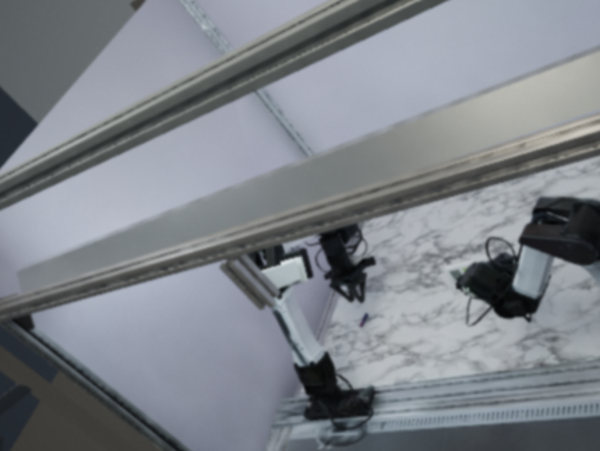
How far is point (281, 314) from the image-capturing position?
1.684 meters

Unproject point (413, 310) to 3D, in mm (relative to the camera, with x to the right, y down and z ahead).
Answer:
(297, 222, 1876)

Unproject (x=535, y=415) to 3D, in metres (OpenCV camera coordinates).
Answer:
(0.470, 0.380, 1.434)

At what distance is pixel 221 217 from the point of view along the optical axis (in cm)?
107.0

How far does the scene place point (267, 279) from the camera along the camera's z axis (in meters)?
1.053

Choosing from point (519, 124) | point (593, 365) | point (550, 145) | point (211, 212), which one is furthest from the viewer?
point (593, 365)

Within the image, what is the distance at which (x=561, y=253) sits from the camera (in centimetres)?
115.6

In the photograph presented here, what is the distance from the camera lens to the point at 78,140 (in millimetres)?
953

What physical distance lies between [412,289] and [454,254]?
0.481ft

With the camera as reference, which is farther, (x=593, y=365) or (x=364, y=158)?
(x=593, y=365)

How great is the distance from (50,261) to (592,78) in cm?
99.0

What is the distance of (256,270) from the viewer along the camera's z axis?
1039 mm

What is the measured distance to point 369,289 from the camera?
2055mm

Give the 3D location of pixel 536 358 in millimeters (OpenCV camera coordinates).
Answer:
(505, 283, 1532)

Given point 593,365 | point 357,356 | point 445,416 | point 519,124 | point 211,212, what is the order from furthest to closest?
point 357,356 > point 445,416 > point 593,365 > point 211,212 > point 519,124

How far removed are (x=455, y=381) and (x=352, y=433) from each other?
27.9cm

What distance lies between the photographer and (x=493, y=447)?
4.737ft

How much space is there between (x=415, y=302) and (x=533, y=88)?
3.855 feet

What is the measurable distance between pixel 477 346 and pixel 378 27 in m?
1.129

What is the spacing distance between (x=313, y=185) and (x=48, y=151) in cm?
38.0

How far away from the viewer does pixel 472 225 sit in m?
1.975

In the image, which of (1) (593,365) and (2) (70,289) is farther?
(1) (593,365)

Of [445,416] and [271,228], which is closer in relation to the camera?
[271,228]
